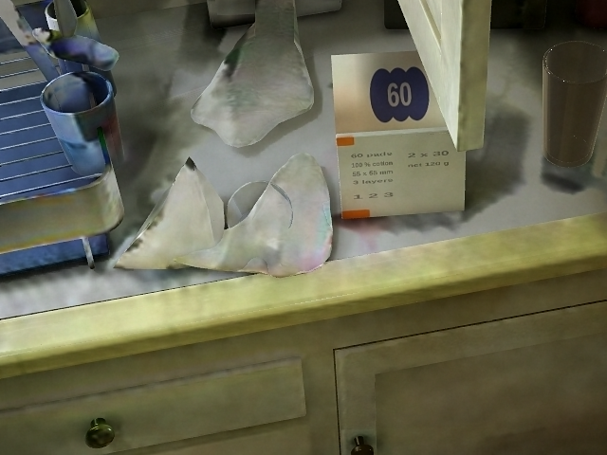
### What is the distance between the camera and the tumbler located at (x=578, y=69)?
Approximately 1.33 metres.

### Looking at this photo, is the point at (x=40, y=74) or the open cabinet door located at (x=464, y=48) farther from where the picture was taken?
I'd go with the point at (x=40, y=74).

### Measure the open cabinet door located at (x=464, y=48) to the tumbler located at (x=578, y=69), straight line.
My estimate is 0.53 metres.

